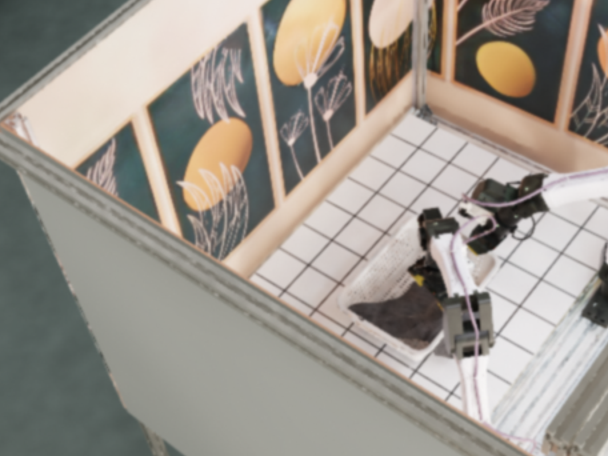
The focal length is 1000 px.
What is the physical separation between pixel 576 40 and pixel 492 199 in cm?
47.5

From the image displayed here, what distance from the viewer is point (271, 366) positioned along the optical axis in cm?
157.7

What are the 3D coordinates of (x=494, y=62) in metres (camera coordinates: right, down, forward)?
(0.501, -0.437, 2.667)

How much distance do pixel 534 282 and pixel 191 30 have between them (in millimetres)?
1092

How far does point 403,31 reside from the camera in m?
2.698

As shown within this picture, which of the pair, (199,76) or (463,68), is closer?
(199,76)

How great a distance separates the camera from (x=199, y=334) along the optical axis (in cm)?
169.8

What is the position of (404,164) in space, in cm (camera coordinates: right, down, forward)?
(27.8, -17.5, 277.4)

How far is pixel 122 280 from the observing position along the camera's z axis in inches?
69.99

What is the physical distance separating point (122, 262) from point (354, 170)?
1.204m

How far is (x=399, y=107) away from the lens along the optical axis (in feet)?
9.511

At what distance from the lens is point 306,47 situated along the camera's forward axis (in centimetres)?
233.4

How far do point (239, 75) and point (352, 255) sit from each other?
2.114 ft

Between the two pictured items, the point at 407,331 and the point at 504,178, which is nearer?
the point at 407,331

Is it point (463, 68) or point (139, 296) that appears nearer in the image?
point (139, 296)

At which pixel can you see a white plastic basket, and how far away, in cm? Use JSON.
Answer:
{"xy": [404, 264], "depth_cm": 254.8}

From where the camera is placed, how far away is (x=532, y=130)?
108.14 inches

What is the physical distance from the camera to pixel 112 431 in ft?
10.475
